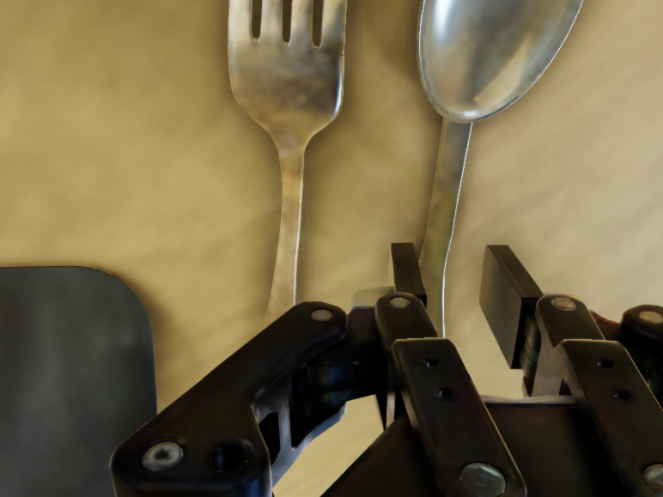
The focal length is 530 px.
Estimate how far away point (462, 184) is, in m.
0.165
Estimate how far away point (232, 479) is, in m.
0.076
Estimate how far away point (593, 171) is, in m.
0.163
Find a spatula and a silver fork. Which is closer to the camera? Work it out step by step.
Spatula: at (12, 439), depth: about 19.5 cm
Silver fork: at (304, 99), depth: about 12.9 cm
Depths: 12.9 < 19.5
Closer to the camera: silver fork
